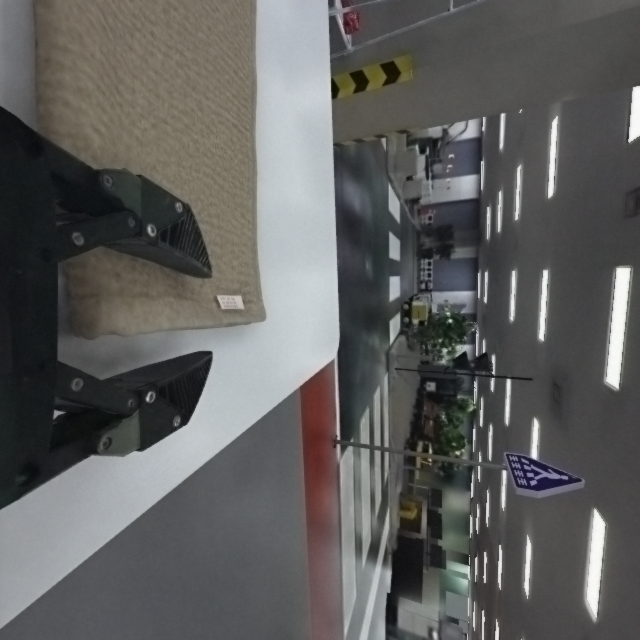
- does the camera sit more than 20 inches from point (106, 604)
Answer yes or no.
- Yes
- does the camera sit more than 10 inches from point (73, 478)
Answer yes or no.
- No
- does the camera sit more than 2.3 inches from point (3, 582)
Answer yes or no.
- Yes
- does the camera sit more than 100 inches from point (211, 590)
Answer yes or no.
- No
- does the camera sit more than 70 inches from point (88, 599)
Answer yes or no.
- No
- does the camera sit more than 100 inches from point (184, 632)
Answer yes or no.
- No
